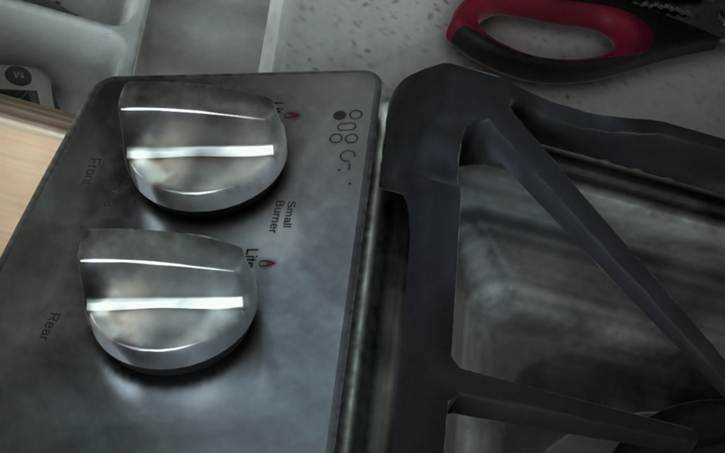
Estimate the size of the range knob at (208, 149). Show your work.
Real size ~ 5.5 cm
Edge pixels: (123, 149), (287, 149)
Apparent size = 287 - 123 = 164 px
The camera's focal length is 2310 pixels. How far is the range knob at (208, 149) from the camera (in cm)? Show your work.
Depth = focal length * real size / apparent size = 2310 * 5.5 / 164 = 77.5 cm
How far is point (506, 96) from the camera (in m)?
0.813
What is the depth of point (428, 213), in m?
0.767
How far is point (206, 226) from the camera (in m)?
0.771
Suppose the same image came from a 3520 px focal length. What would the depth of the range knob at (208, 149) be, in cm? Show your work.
Depth = focal length * real size / apparent size = 3520 * 5.5 / 164 = 118.0 cm
